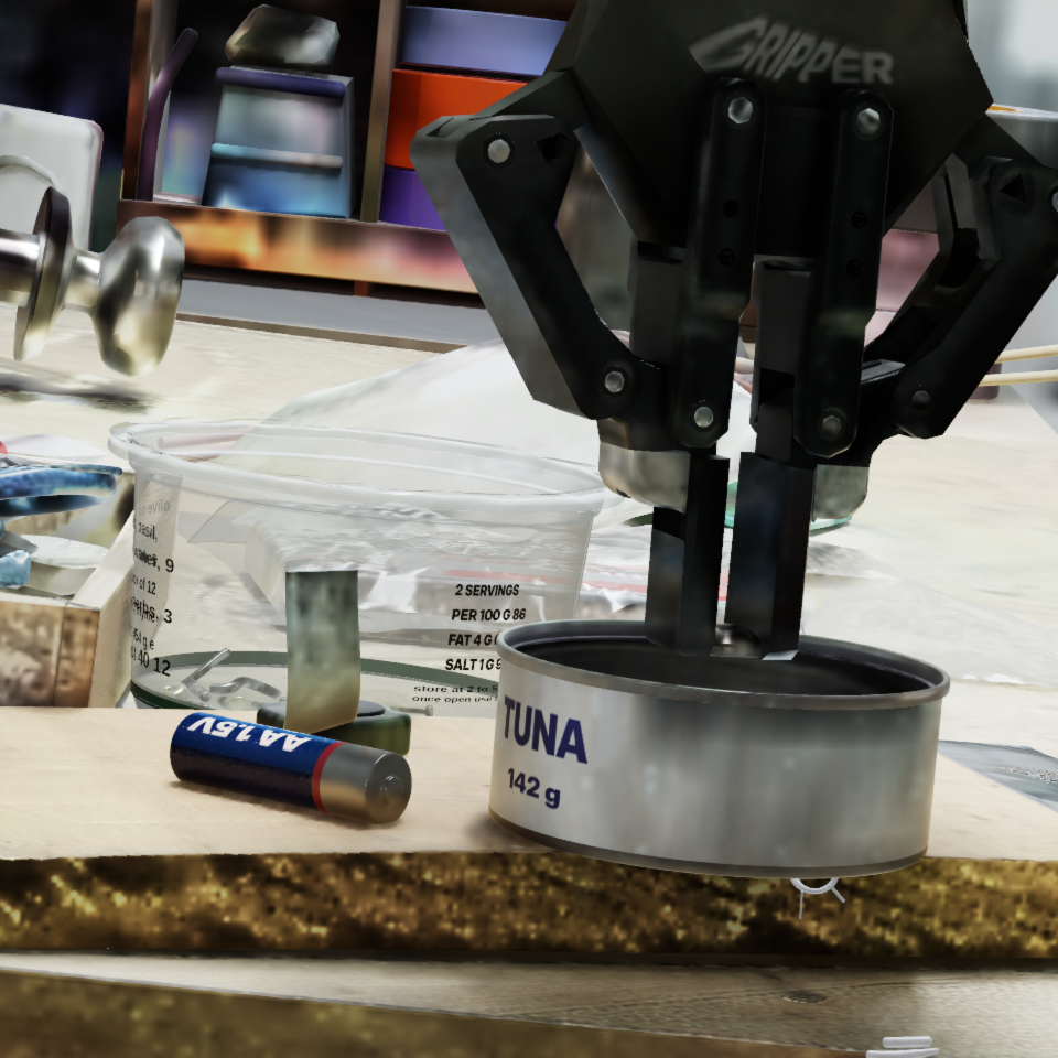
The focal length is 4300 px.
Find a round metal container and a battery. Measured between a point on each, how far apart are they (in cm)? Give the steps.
Round metal container: at (650, 735), depth ≈ 77.5 cm
Battery: at (284, 769), depth ≈ 80.5 cm
Difference across the image ≈ 6.9 cm
Depth difference = 80.5 − 77.5 = 3.0 cm
Distance = √(difference across the image² + depth difference²) = √(6.9² + 3.0²) = 7.5 cm
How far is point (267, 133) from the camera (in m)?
2.119
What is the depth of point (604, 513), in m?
1.299
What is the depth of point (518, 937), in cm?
78.6
